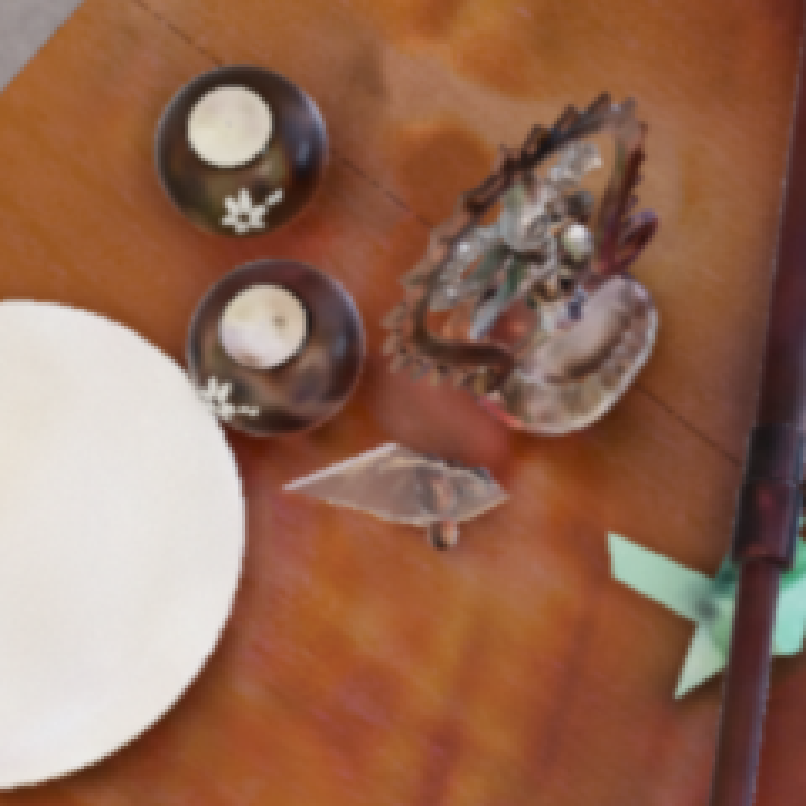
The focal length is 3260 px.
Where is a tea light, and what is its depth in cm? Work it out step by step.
Position in the image: (273, 340)
Opposite edges: (263, 282), (263, 372)
Size in pixels = 372 - 282 = 90 px
Actual size ≈ 4.0 cm
Depth = focal length · actual size / size in pixels = 3260 · 4.0 / 90 = 144.9 cm
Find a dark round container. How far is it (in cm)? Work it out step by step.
Position in the image: (250, 401)
Opposite edges: (188, 347), (366, 347)
Size in pixels = 366 - 188 = 178 px
Actual size ≈ 7.7 cm
Depth = focal length · actual size / size in pixels = 3260 · 7.7 / 178 = 141.0 cm
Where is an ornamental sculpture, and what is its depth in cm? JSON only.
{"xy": [518, 361], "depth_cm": 139.1}
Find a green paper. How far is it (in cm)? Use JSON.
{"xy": [646, 575], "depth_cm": 140.1}
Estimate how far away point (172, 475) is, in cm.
143.1
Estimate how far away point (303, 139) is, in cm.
142.5
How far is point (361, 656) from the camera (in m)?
1.411
